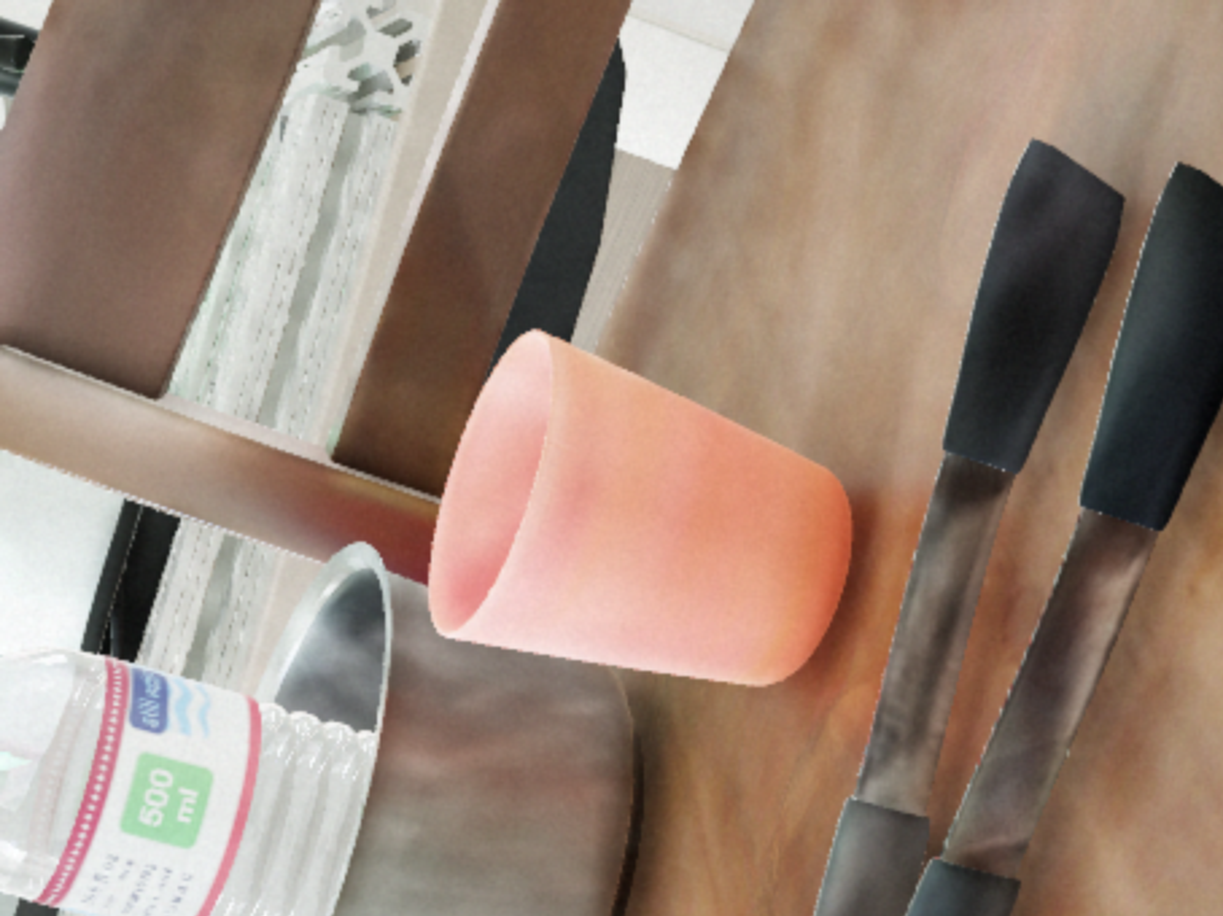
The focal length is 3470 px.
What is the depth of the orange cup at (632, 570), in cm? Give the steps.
Physical size: about 6.5 cm
Edges: (602, 662), (689, 401)
Size in the image = sqrt((689 - 602)^2 + (662 - 401)^2) = 275 px
Distance from the camera = focal length * physical size / size in the image = 3470 * 6.5 / 275 = 82.0 cm
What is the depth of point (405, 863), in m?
0.873
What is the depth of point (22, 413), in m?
1.126
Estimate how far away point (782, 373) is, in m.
0.922
